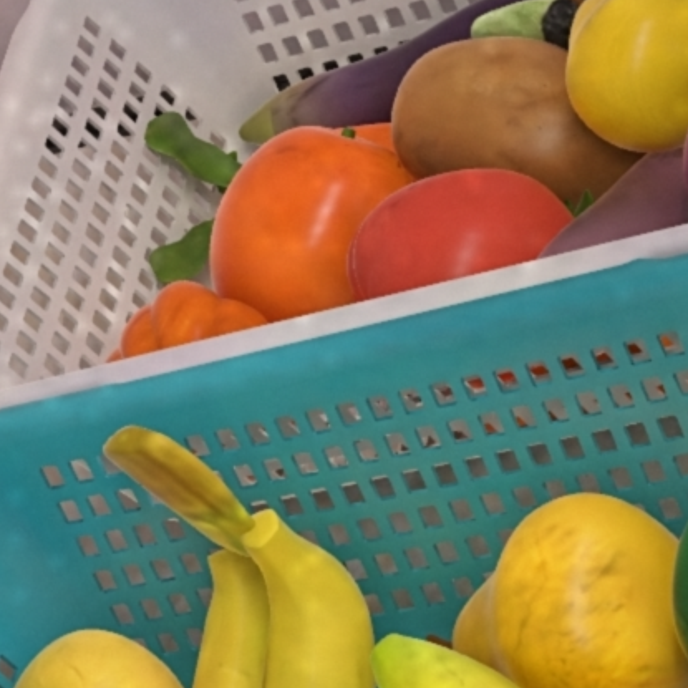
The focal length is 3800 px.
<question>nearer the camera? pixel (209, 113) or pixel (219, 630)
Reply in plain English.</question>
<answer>Going with pixel (219, 630).</answer>
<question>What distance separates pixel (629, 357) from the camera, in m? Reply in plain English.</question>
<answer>It's about 1.09 metres away.</answer>
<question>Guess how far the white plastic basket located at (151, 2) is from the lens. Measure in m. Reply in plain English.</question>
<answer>The white plastic basket located at (151, 2) sits about 1.37 metres away.</answer>
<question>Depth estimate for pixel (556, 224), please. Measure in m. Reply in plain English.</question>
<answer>Depth: 1.20 metres.</answer>
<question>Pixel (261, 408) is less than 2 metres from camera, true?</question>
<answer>yep</answer>
